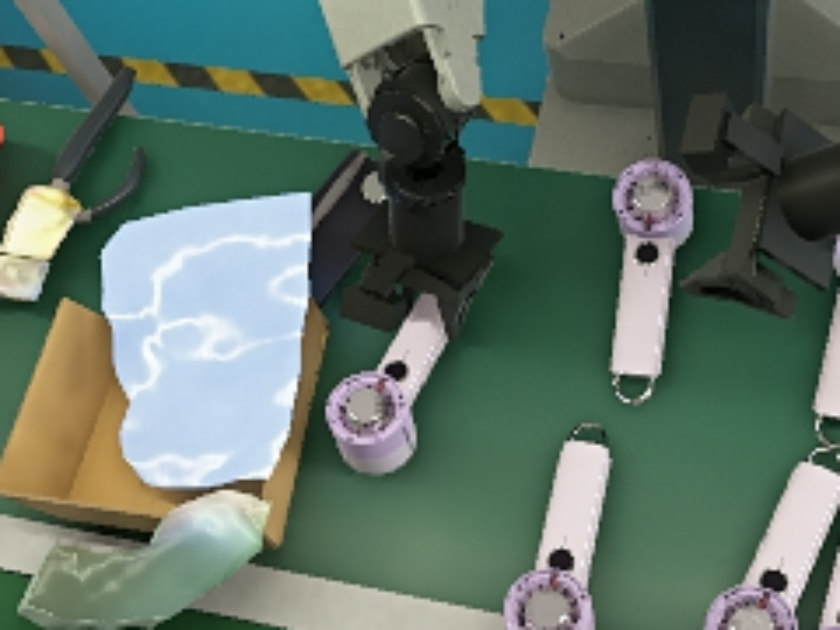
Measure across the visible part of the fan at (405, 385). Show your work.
Actual size ≈ 13.1 cm
Opposite edges: (343, 454), (447, 340)
Size in pixels = √((447 − 343)² + (454 − 340)²) = 154 px
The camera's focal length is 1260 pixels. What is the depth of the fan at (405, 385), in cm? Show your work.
Depth = focal length × actual size ÷ size in pixels = 1260 × 13.1 ÷ 154 = 107.2 cm
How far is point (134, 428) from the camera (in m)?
1.051
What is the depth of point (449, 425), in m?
1.038
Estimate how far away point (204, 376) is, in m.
1.054
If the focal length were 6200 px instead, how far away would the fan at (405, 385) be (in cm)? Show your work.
Depth = focal length × actual size ÷ size in pixels = 6200 × 13.1 ÷ 154 = 527.4 cm
